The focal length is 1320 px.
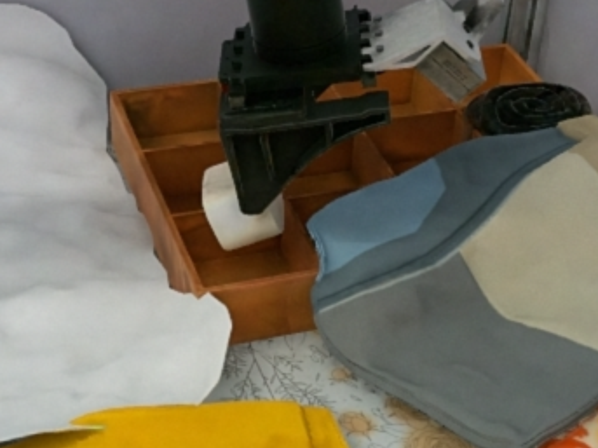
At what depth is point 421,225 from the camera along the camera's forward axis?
888 millimetres

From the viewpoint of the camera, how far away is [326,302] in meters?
0.856

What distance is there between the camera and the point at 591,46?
1070mm

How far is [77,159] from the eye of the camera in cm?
102.2

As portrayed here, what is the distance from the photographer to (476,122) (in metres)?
1.018

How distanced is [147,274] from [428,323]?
201 mm

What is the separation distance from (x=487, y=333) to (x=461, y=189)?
4.01 inches

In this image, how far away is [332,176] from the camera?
1034 mm

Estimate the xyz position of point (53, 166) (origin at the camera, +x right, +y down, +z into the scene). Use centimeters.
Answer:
(-18.6, -4.3, 100.9)

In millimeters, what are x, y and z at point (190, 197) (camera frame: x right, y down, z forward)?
(-81, -20, 1002)

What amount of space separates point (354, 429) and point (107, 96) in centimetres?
42.2

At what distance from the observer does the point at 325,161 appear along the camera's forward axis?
1030 millimetres

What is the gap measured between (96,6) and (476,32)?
376 mm

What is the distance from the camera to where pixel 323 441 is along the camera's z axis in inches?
31.03

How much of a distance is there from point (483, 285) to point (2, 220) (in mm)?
341

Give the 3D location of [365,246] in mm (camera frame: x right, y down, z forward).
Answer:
(44, 15, 871)

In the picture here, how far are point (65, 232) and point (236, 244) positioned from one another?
14.2 centimetres

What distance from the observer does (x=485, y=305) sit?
0.885 m
